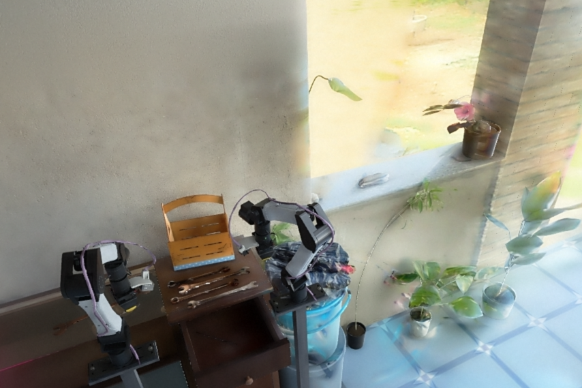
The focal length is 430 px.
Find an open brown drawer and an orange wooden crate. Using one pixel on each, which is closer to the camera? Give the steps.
Open brown drawer: pixel (253, 360), depth ~ 143.4 cm
Orange wooden crate: pixel (197, 222), depth ~ 180.3 cm
Comparison: 143.4 < 180.3
Answer: open brown drawer
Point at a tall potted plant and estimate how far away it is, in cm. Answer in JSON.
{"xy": [354, 341], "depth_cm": 259.9}
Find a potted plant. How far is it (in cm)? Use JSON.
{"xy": [421, 320], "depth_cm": 265.4}
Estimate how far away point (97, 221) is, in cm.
164.9
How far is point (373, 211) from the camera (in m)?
2.279
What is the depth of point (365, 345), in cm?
267.4
